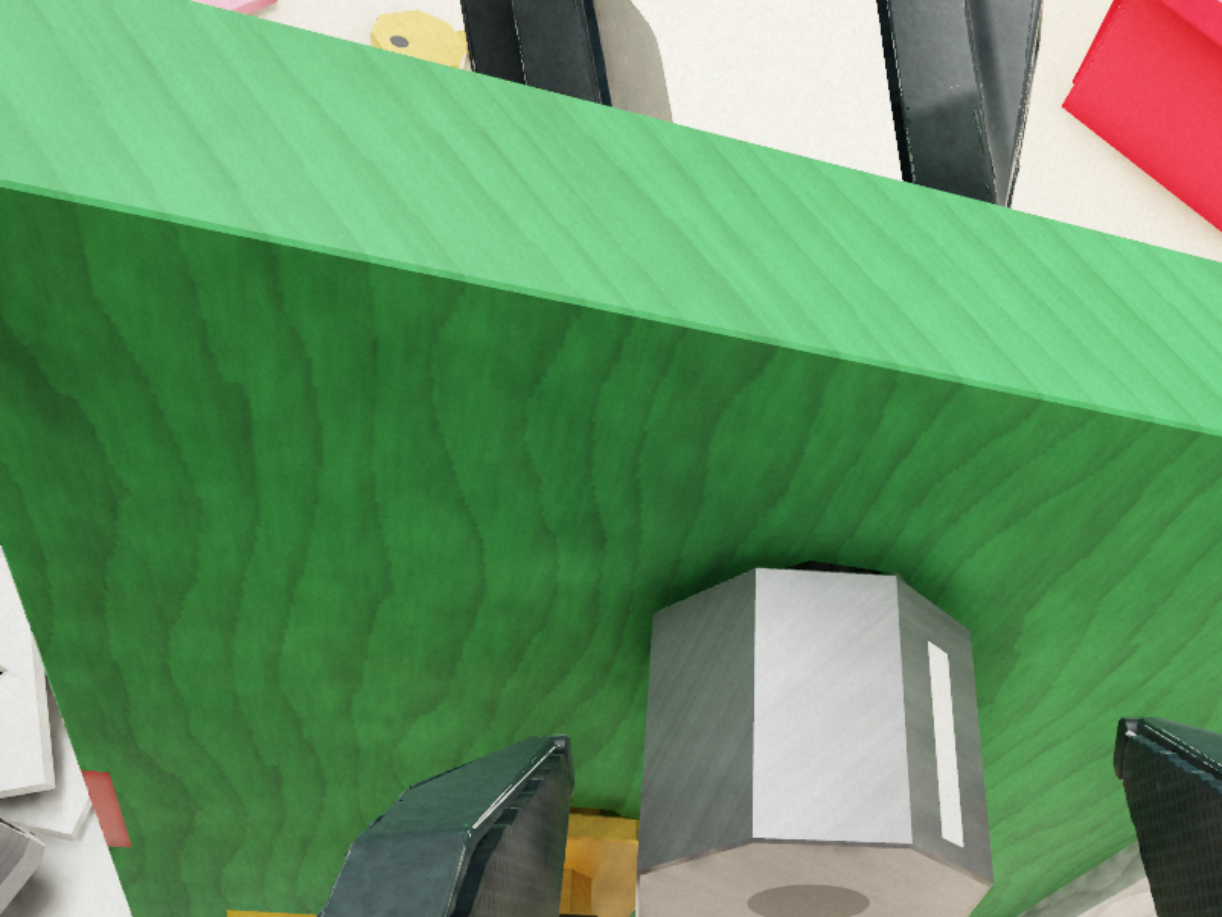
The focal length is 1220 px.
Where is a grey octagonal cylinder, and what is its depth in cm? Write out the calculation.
Pixel: (857, 680)
Edge pixels: (644, 753), (982, 768)
Span in pixels = sqrt((982 - 644)**2 + (768 - 753)**2) = 338 px
Actual span ~ 2.8 cm
Depth = focal length * actual span / span in pixels = 1220 * 2.8 / 338 = 10.1 cm
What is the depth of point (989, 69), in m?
0.119
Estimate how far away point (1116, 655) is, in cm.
12.0
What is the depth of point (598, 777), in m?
0.140
